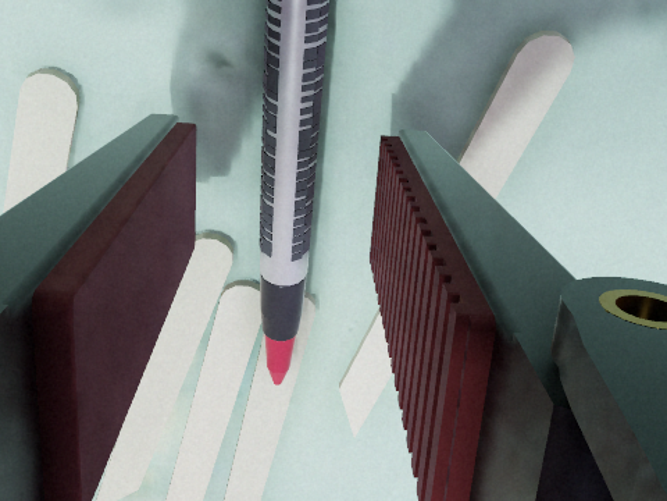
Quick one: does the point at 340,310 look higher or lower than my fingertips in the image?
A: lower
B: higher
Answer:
A
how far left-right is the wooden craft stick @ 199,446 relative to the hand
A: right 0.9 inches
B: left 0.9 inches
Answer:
B
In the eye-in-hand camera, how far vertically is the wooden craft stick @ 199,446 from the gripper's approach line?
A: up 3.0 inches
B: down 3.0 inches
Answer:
B
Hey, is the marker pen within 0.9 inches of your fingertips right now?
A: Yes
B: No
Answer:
A
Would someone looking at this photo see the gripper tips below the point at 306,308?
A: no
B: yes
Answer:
A
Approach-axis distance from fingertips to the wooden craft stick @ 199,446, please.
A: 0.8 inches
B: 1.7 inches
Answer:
B
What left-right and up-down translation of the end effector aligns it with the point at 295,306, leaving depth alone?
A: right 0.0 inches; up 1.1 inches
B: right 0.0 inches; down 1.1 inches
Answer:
B
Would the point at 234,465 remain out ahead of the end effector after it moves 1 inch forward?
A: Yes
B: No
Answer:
A
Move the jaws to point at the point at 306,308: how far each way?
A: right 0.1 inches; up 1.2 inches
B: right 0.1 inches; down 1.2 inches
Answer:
B
